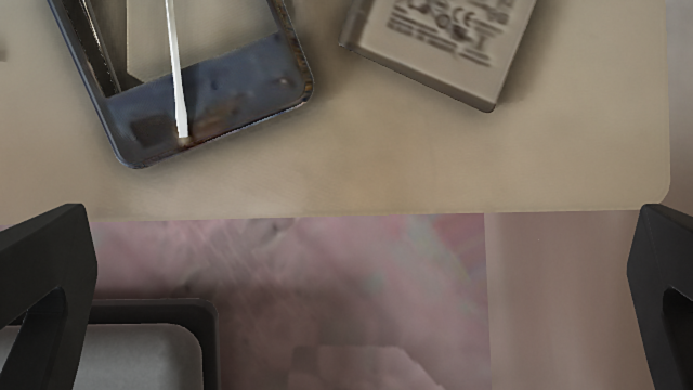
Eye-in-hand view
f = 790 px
Find the depth of the spot at pixel x=139, y=61. Reply in plain English.
=> In camera coordinates, the spot at pixel x=139, y=61 has a depth of 27.5 cm.
Could you check which is nearer to the camera, the spot at pixel x=206, y=378 or the spot at pixel x=235, y=53? Reply in plain English.
=> Between the spot at pixel x=206, y=378 and the spot at pixel x=235, y=53, the one more in the foreground is the spot at pixel x=235, y=53.
Looking at this photo, what's the depth of the spot at pixel x=139, y=333? Reply in plain English.
=> The spot at pixel x=139, y=333 is at a depth of 86.0 cm.
What distance is there between the spot at pixel x=139, y=61 and the spot at pixel x=139, y=333? Reply in plain English.
=> The actual distance between the spot at pixel x=139, y=61 and the spot at pixel x=139, y=333 is close to 63.7 cm.
What's the distance from my viewpoint to the spot at pixel x=57, y=378? Reply in plain English.
=> Looking through the camera, the spot at pixel x=57, y=378 is about 11.6 cm away.
